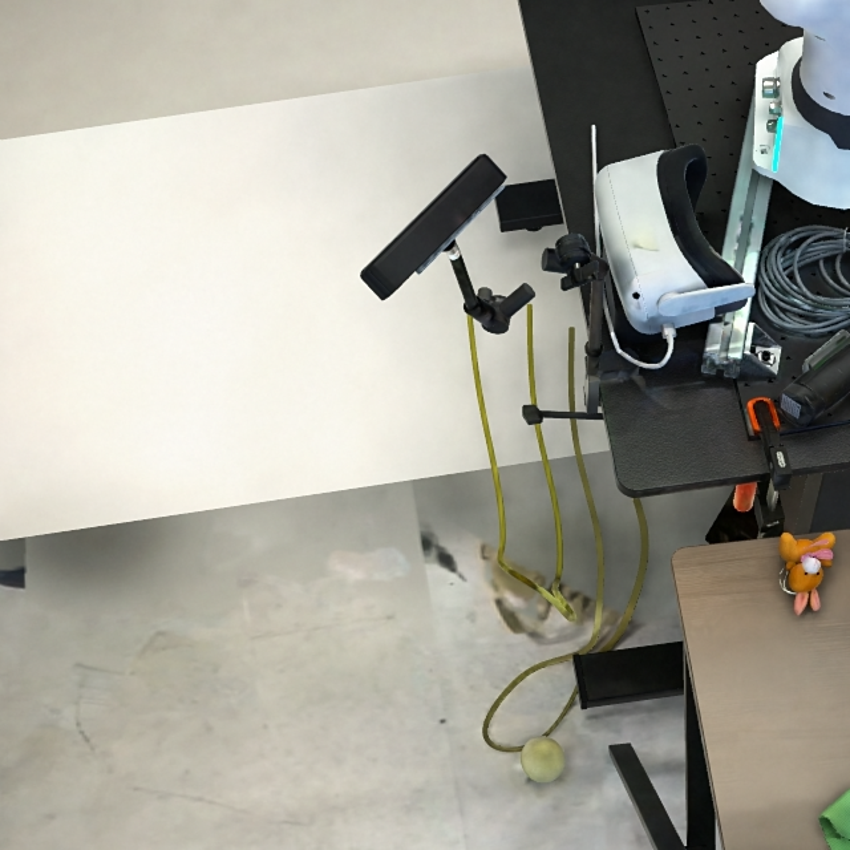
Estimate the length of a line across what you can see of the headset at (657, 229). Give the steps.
Real size ~ 19.0 cm
Endpoints: (633, 158), (689, 324)
Size in pixels = sqrt((689 - 633)**2 + (324 - 158)**2) = 175 px
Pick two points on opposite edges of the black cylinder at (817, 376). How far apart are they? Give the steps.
Real size ~ 5.5 cm
Endpoints: (804, 360), (839, 401)
Size in pixels = sqrt((839 - 804)**2 + (401 - 360)**2) = 54 px
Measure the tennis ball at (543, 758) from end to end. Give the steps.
Real size ~ 6.1 cm
Endpoints: (543, 735), (543, 782)
Size in pixels = 782 - 735 = 47 px
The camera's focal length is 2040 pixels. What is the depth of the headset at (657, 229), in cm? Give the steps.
Distance from the camera = focal length * real size / size in pixels = 2040 * 19.0 / 175 = 221.5 cm
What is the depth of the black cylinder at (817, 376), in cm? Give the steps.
Distance from the camera = focal length * real size / size in pixels = 2040 * 5.5 / 54 = 207.8 cm
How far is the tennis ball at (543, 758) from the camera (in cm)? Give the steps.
Distance from the camera = focal length * real size / size in pixels = 2040 * 6.1 / 47 = 264.8 cm
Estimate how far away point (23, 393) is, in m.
3.099
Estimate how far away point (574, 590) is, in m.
2.884
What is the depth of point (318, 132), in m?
3.335
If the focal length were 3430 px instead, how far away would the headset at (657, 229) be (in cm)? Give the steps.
Distance from the camera = focal length * real size / size in pixels = 3430 * 19.0 / 175 = 372.4 cm
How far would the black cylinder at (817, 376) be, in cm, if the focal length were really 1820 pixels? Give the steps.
Distance from the camera = focal length * real size / size in pixels = 1820 * 5.5 / 54 = 185.4 cm
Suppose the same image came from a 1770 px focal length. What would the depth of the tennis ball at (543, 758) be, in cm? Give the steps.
Distance from the camera = focal length * real size / size in pixels = 1770 * 6.1 / 47 = 229.7 cm
